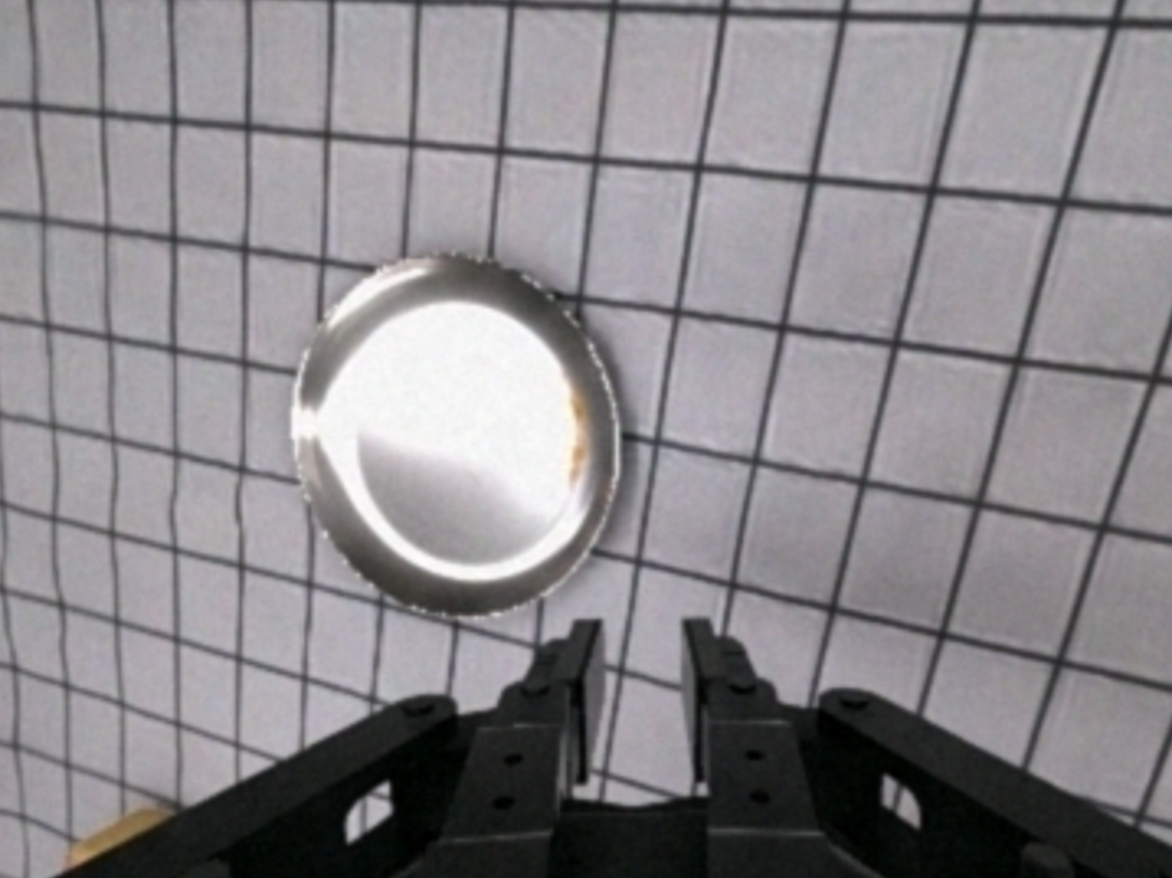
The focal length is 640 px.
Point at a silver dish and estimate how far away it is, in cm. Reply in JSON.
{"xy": [410, 430], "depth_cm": 26.3}
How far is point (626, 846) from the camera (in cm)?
7.5
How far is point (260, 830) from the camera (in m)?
0.077
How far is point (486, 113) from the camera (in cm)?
23.4
